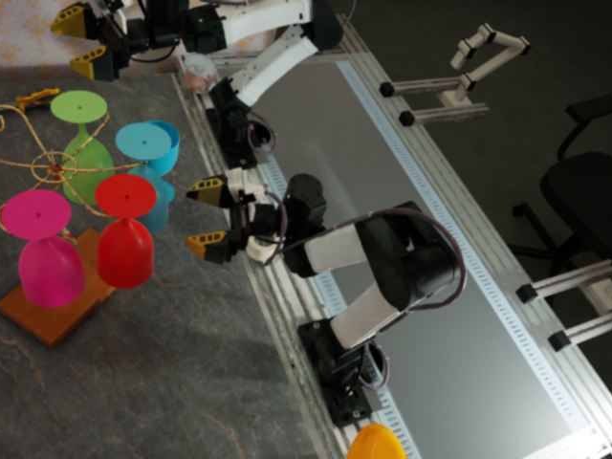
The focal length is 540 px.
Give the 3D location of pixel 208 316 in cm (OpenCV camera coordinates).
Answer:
(-18.0, 16.1, 101.1)

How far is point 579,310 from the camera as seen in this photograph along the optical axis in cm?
227.0

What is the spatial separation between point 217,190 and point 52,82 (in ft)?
2.056

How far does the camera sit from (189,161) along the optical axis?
122.9 centimetres

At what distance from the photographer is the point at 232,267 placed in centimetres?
108.7

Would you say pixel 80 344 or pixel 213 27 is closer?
pixel 80 344

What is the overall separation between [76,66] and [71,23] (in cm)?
10.8

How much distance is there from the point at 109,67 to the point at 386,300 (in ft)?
1.971

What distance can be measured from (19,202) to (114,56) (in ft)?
1.176

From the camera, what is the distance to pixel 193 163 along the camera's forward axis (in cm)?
122.8

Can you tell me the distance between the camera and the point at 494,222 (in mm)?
2474

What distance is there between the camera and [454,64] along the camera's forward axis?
1.460 metres

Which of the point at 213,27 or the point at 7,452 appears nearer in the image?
the point at 7,452

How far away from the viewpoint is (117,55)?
0.917 meters

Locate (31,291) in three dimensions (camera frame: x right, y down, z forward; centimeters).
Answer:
(-37.1, 8.3, 74.1)

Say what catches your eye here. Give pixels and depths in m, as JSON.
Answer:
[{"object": "light blue wine glass", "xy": [132, 140], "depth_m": 0.771}, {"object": "red wine glass", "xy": [116, 244], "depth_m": 0.754}, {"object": "green wine glass", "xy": [91, 104], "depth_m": 0.805}, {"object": "pink wine glass", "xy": [54, 271], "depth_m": 0.718}]

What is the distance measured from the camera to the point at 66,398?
871 millimetres
